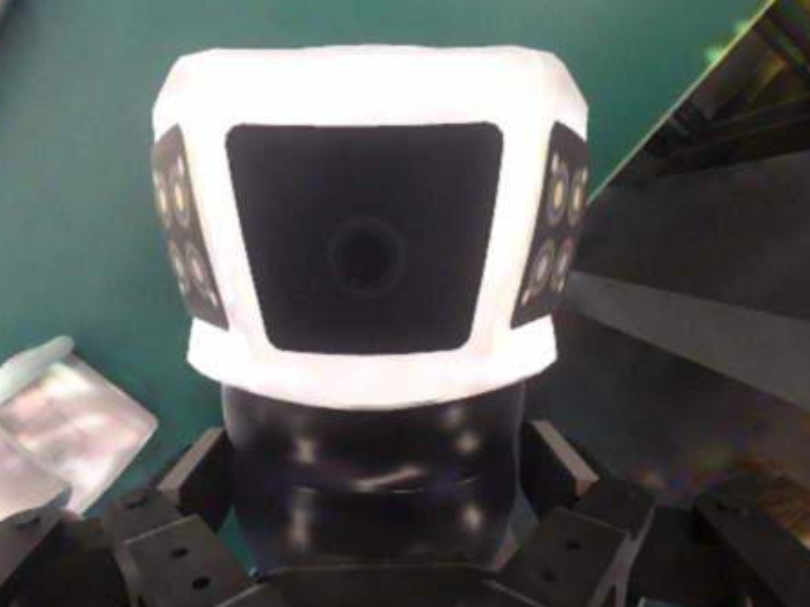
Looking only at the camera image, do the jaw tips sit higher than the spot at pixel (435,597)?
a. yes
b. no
a

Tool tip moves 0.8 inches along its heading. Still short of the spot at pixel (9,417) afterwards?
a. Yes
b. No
a

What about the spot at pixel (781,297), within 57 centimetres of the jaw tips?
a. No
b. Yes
b

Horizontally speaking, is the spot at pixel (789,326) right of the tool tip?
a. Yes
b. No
a

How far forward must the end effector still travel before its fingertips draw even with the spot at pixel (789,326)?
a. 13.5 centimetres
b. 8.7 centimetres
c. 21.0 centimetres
a

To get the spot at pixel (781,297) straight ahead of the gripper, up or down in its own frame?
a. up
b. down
a

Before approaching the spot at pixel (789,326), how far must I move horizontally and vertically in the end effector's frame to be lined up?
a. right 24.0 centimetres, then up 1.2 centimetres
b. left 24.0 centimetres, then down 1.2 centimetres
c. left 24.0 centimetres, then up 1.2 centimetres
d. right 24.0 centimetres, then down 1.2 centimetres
a

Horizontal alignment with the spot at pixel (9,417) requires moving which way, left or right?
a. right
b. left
b

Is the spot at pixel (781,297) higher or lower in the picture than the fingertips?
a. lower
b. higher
b

